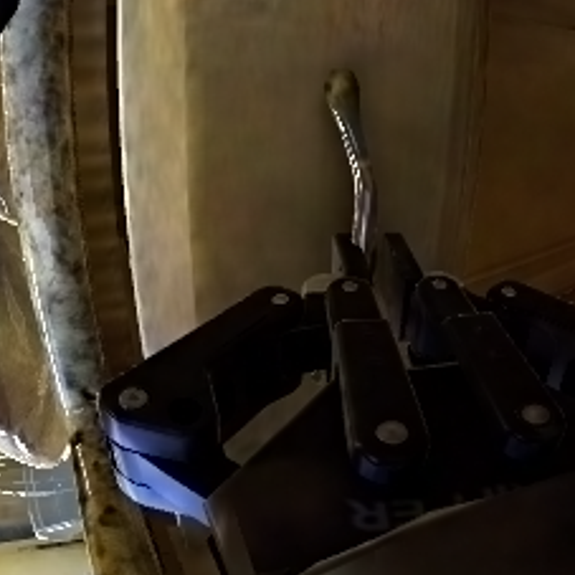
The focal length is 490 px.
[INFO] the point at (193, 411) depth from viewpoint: 9 centimetres
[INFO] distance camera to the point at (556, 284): 45 centimetres
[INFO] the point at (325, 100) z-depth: 15 centimetres
